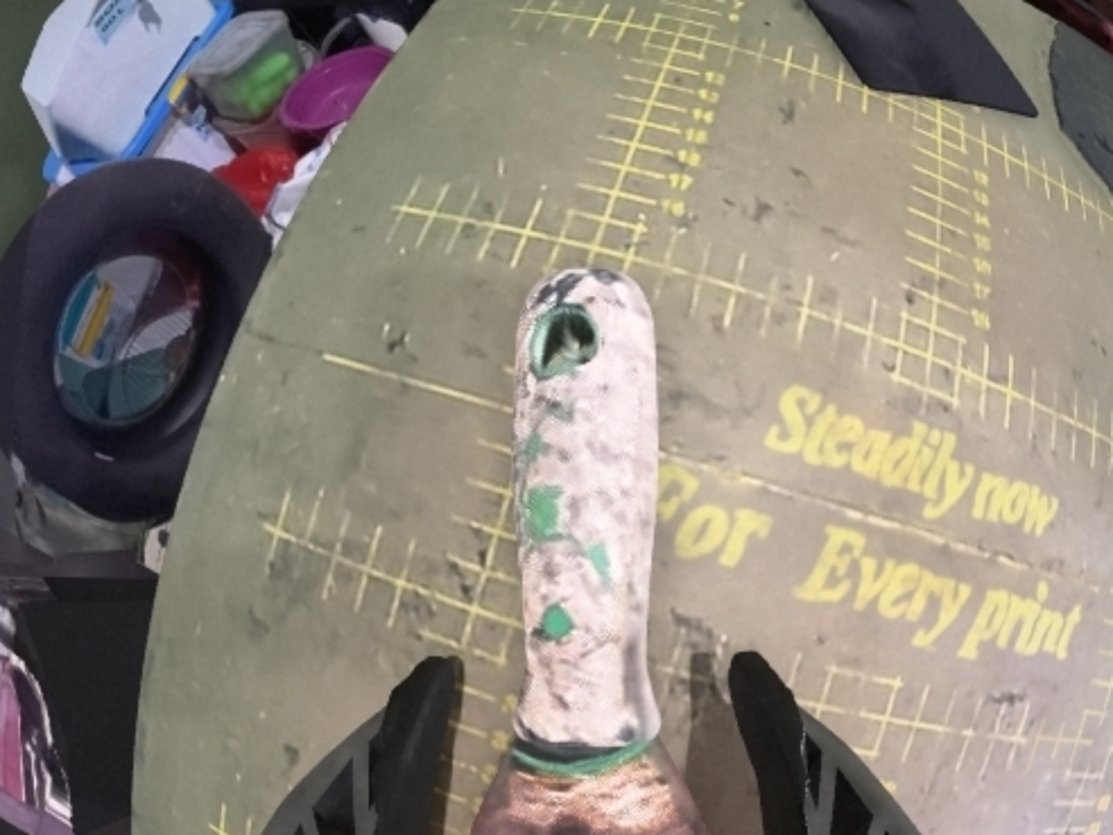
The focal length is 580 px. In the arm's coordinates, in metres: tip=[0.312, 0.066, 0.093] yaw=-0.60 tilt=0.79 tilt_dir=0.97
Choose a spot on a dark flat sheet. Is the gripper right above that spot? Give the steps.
Dark flat sheet: at (921, 53)
Spot straight below the gripper: (593, 682)
Error right in the image ≈ 0.127 m
Error up in the image ≈ 0.213 m
Image right, in the arm's axes = (cos(yaw), sin(yaw)) = (cos(-0.60), sin(-0.60)) = (0.825, -0.565)
Image up, in the arm's axes = (-sin(yaw), cos(yaw)) = (0.565, 0.825)
Move = error right · image right + error up · image up = 0.127 · (0.825, -0.565) + 0.213 · (0.565, 0.825) = (0.225, 0.104) m
Target = tip + move = (0.312, 0.066) + (0.225, 0.104) = (0.537, 0.170) m
Length of the move = √(0.225² + 0.104²) = 0.248 m
Lined up (within 0.02 m)? 0.248 ≥ 0.02, so no
